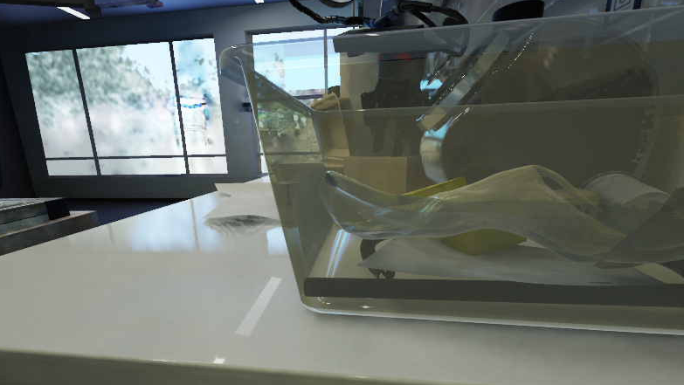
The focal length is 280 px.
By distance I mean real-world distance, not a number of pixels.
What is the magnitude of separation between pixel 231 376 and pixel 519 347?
115mm

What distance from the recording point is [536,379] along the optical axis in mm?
99

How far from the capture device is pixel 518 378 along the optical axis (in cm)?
9.9

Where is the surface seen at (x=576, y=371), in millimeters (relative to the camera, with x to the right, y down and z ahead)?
(83, 65, 103)

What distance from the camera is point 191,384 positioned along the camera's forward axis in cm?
10.3

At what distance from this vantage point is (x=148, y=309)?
139mm

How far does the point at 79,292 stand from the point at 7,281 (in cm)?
6.4

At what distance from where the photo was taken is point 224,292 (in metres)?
0.156

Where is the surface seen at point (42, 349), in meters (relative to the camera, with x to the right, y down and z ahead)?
(-0.128, 0.067, 0.108)

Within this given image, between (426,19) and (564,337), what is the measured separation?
11.86 inches

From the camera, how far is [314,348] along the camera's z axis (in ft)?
0.366

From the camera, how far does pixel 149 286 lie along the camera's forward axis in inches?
6.42

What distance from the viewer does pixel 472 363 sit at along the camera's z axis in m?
0.105

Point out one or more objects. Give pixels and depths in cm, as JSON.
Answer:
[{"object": "clear plastic bin", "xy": [474, 174], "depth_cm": 10.9}]

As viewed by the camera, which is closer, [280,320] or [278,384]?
[278,384]

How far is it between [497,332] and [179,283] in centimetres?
17.5

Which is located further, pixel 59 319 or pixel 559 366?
pixel 59 319

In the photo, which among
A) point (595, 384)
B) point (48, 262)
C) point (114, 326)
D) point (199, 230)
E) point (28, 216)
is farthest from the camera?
point (28, 216)
